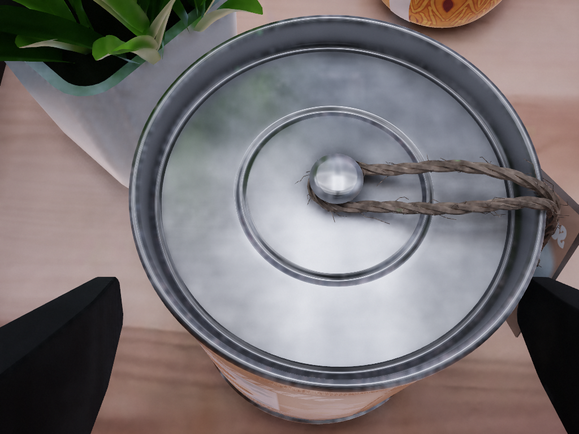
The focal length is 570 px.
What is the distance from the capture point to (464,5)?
21.4 cm

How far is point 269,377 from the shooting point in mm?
90

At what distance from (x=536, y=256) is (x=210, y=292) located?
0.187 feet

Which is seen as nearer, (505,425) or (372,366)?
(372,366)

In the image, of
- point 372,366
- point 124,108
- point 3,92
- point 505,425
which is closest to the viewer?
point 372,366

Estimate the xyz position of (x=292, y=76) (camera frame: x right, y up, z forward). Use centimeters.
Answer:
(0.1, 3.0, 12.0)

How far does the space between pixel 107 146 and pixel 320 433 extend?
0.106 meters

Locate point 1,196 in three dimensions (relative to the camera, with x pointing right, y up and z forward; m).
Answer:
(-0.102, 0.007, 0.204)

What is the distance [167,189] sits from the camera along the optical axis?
11.0cm

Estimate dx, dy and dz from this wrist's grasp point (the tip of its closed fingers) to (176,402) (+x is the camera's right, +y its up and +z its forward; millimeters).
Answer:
(-41, -39, 60)

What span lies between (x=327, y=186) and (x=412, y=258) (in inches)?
0.80

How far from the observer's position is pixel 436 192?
0.360ft

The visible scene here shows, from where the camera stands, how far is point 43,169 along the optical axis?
20.8 centimetres

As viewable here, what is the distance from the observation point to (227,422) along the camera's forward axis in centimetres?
17.4

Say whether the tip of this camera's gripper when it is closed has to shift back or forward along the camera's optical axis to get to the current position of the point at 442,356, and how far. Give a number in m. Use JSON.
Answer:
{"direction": "back", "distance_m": 0.024}

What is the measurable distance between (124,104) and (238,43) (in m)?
0.046

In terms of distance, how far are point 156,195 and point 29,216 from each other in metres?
0.112

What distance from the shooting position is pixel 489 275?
104 mm

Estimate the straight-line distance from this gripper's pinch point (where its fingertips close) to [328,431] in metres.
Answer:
0.074

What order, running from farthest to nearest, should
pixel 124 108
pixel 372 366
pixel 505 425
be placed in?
pixel 505 425
pixel 124 108
pixel 372 366

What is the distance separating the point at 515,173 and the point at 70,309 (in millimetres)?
79

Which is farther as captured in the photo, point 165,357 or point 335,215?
point 165,357

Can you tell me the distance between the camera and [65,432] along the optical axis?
88mm

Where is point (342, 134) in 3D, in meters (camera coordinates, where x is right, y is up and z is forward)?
(0.011, 0.016, 0.114)

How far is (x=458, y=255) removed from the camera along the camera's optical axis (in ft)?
0.344

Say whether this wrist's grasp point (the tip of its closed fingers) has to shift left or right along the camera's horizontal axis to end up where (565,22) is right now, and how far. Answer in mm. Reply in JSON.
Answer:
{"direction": "right", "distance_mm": 107}

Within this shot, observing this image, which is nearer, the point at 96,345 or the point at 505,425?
the point at 96,345
